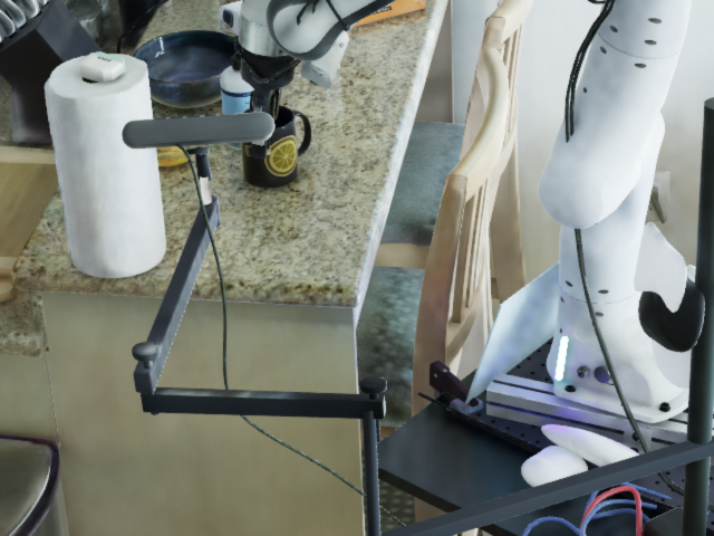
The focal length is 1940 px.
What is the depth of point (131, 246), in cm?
268.5
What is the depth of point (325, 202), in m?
2.851
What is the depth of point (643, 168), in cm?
254.2
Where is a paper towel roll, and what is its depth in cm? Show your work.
Pixel: (125, 203)
Edge pixels: (56, 171), (157, 161)
Span in the image = √((157 - 56)² + (171 - 161)²) = 101 px
Actual span ≈ 14.5 cm
Depth = focal length · actual span / span in the image = 1940 · 14.5 / 101 = 278.5 cm
